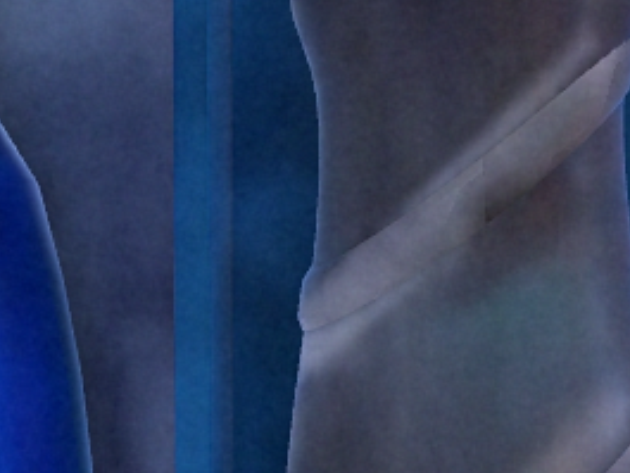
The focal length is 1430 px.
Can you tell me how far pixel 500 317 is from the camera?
2.99 inches

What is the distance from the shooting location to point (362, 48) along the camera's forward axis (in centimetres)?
8.0

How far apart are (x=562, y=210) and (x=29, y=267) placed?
0.036 m

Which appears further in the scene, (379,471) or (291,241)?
(291,241)

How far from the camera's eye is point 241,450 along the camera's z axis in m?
0.102

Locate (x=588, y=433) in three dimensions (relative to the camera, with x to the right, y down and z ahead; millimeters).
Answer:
(15, 11, 76)

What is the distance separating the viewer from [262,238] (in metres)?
0.103

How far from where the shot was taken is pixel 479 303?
76 mm

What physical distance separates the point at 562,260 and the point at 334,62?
17 mm

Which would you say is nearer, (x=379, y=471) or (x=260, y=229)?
(x=379, y=471)

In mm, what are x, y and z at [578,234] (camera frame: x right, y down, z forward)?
(14, 0, 78)

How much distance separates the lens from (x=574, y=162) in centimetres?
7.9

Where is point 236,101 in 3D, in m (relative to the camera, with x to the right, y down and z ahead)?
(-0.006, -0.010, 0.104)

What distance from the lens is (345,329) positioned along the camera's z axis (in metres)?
0.079

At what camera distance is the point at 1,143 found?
3.77 inches

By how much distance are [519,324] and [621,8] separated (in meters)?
0.019

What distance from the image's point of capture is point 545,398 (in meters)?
0.075

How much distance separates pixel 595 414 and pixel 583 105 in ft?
0.055
